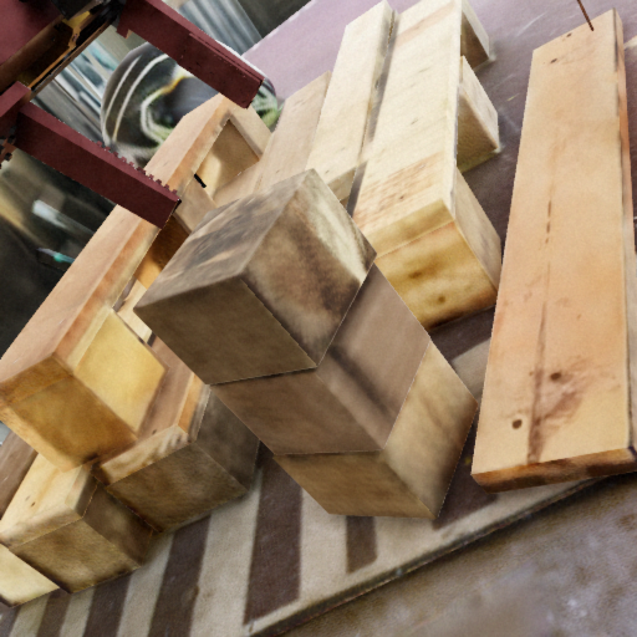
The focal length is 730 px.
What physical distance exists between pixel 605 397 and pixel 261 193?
21.0cm

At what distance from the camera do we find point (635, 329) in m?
0.416

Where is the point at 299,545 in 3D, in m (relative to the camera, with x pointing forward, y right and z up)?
(0.470, -0.012, -0.146)

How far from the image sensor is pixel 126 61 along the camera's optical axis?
4.097 ft

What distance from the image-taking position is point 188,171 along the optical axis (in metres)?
0.729

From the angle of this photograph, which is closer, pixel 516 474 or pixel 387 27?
pixel 516 474

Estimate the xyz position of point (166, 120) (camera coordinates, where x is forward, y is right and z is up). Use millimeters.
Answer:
(1218, -253, 330)

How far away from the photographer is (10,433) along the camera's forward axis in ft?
2.284

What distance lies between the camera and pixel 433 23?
0.817 meters

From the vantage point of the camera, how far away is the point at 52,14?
1.074 feet

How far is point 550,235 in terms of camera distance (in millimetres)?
513

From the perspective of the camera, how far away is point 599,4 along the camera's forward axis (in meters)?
0.815

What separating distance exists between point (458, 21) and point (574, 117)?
256 millimetres

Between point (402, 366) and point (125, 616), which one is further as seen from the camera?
point (125, 616)

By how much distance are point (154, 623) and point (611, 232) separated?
0.402m

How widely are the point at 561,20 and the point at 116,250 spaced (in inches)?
23.12

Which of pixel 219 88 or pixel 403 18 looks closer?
pixel 219 88
